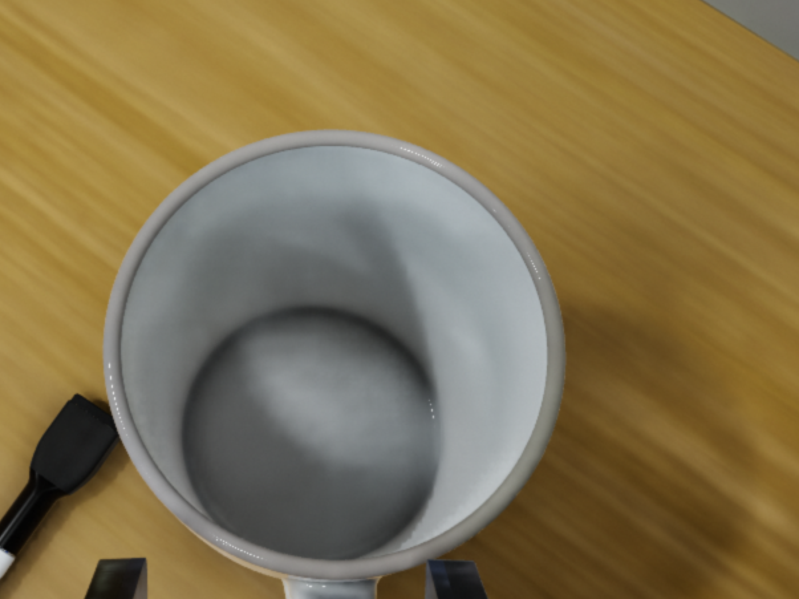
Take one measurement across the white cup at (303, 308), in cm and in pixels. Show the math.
Real span: about 8.9 cm
Opposite edges: (207, 165), (461, 544)
Span in pixels = sqrt((461 - 207)^2 + (544 - 165)^2) = 456 px
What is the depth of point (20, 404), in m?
0.330
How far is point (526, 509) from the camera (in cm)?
32.0
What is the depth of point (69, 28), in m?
0.367
